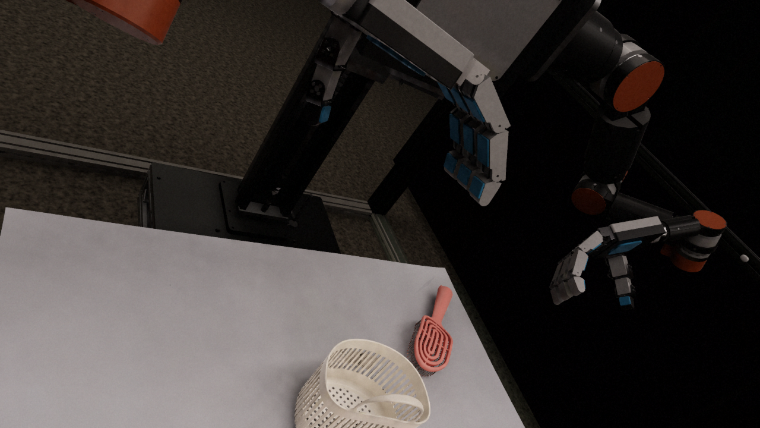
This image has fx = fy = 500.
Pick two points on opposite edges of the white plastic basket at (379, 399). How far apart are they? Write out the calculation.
Physical size ≈ 16.5 cm
Edge pixels: (305, 383), (423, 383)
Apparent size = 423 − 305 = 118 px
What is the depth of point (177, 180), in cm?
130.5
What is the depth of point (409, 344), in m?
0.89
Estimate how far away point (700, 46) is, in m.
1.65
